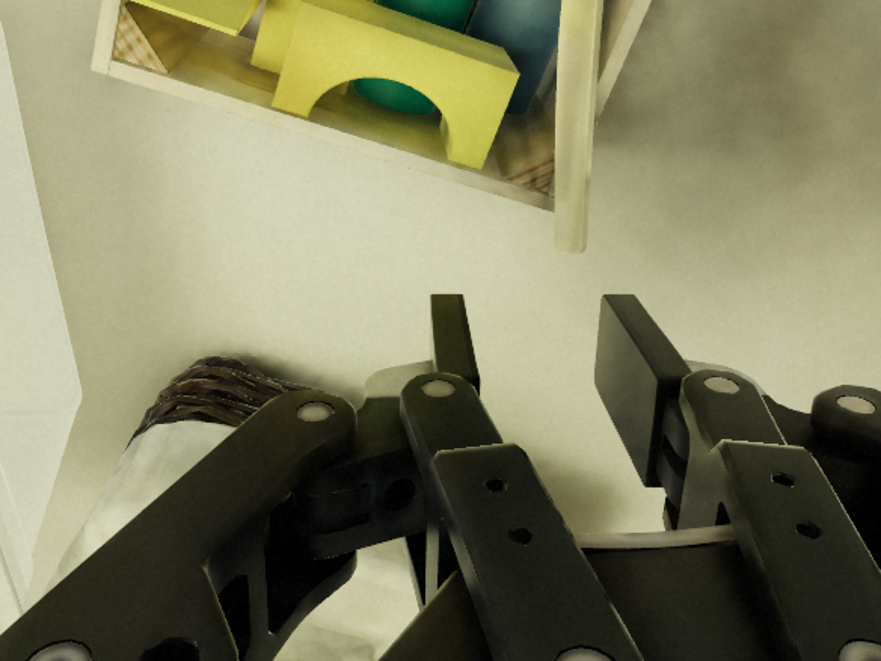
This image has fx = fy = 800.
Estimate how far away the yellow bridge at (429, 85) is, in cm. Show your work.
True size ≈ 6.0 cm
Endpoints: (289, 43), (505, 109)
Size in pixels = √((505 - 289)² + (109 - 43)²) = 226 px
Distance from the camera = focal length × true size / size in pixels = 800 × 6.0 / 226 = 21.2 cm
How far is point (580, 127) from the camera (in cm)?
21.4
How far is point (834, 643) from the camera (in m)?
0.072
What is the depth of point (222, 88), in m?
0.215
